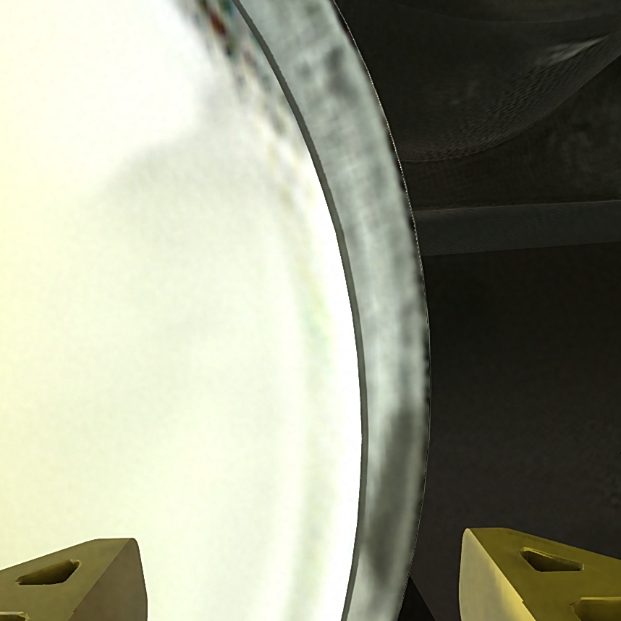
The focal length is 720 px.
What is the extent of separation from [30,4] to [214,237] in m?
0.07

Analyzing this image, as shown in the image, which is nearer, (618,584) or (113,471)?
(618,584)

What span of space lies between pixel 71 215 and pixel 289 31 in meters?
0.07

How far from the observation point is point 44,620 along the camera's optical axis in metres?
0.07

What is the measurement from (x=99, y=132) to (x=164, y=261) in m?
0.04

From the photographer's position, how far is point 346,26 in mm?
169

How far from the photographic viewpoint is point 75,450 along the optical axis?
16.6cm

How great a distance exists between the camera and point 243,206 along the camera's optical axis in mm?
165

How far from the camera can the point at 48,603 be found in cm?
7.1

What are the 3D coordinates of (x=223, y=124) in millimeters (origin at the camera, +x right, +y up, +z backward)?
(-20, 43, -166)

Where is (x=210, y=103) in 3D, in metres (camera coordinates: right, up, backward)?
(-0.023, 0.048, -0.166)

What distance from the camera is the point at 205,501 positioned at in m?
0.16

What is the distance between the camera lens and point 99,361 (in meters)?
0.17

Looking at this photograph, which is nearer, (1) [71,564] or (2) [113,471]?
(1) [71,564]

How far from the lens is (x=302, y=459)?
0.16 m

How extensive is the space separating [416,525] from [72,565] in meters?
0.10

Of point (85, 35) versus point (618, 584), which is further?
point (85, 35)

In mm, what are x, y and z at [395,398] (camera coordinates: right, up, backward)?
(20, -20, -165)

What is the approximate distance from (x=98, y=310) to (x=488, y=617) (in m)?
0.12

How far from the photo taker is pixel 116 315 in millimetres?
166

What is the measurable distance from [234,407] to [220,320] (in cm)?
2.0
